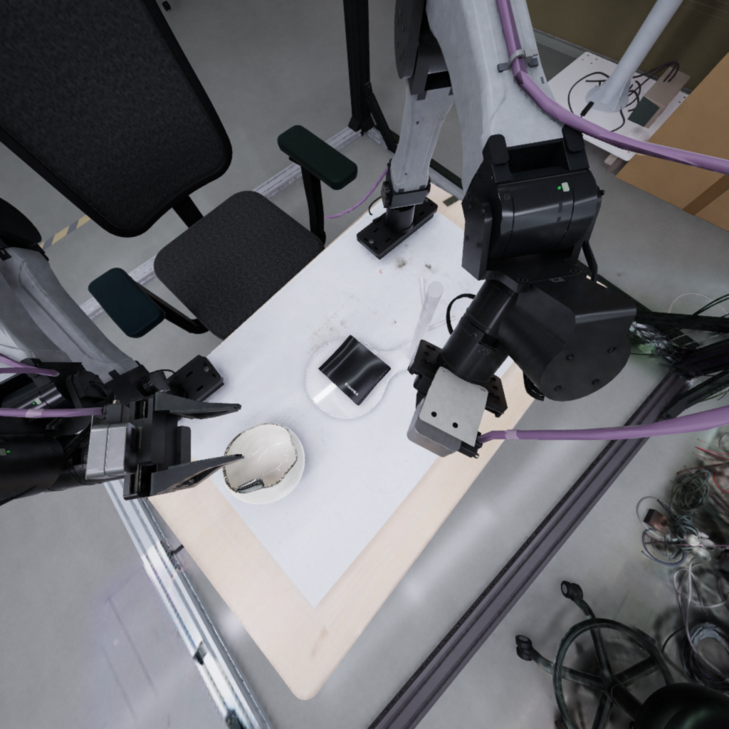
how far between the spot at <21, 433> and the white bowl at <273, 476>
about 34 centimetres
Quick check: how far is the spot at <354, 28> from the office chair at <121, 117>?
about 121 centimetres
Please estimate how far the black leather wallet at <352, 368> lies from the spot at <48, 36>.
about 97 centimetres
